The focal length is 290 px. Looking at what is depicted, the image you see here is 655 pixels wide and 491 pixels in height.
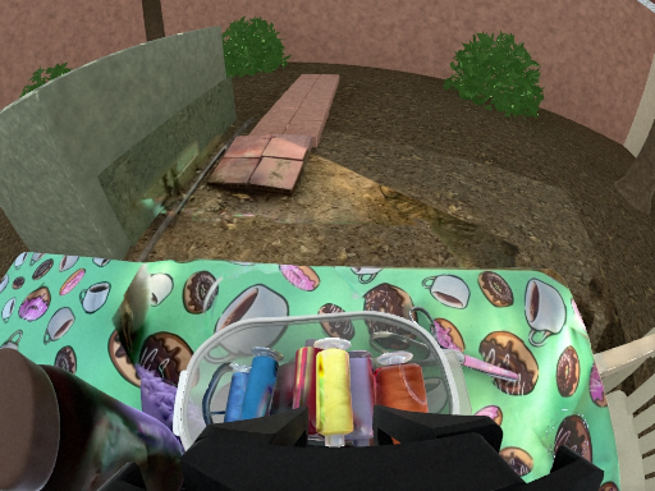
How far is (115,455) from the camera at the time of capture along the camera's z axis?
84 mm

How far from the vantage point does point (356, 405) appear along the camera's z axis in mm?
149

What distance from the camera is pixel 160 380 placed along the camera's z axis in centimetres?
19.4

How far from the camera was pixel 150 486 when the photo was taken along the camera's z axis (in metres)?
0.101

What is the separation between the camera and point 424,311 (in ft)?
0.803

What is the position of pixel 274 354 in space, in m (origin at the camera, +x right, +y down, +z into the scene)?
(-0.035, 0.071, 0.179)

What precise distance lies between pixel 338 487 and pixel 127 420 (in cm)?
13.7

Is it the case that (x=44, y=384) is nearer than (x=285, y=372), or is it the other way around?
(x=44, y=384)

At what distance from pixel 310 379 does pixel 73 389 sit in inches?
5.12

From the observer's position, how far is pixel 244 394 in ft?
0.520

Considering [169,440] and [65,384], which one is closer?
[65,384]

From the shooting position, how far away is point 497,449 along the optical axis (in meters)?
0.054

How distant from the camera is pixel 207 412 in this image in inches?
5.78

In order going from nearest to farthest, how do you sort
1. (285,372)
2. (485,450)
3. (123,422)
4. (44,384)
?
(485,450) < (44,384) < (123,422) < (285,372)

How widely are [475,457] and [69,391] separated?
0.492ft

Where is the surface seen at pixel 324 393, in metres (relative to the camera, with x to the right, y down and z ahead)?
(-0.002, 0.081, 0.146)

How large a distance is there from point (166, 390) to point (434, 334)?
8.87 inches
